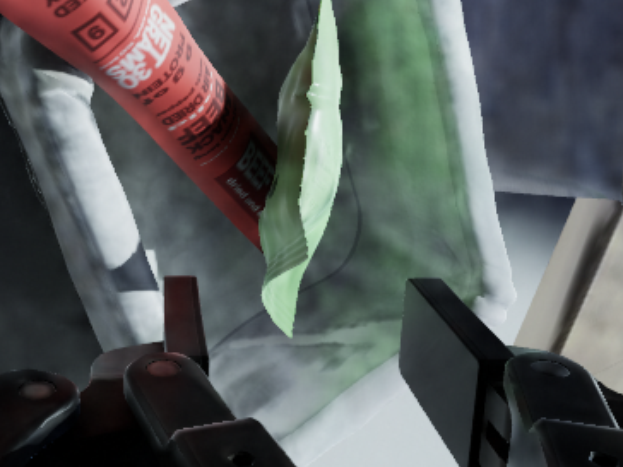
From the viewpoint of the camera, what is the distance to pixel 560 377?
0.128 m

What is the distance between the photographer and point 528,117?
0.442 metres

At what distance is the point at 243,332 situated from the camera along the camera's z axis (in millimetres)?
331

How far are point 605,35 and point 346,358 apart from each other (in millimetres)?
262

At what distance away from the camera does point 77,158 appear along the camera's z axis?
196 millimetres

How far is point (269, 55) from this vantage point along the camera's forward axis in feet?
1.013

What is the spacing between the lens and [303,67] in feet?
0.794

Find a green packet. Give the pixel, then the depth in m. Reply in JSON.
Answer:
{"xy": [312, 93], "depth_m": 0.237}

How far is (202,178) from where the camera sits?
0.255 meters

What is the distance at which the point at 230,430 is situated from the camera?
9.8 cm

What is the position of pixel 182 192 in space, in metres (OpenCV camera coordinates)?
(-0.050, -0.016, 0.301)

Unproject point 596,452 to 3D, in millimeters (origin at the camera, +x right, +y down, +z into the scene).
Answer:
(31, 24, 102)
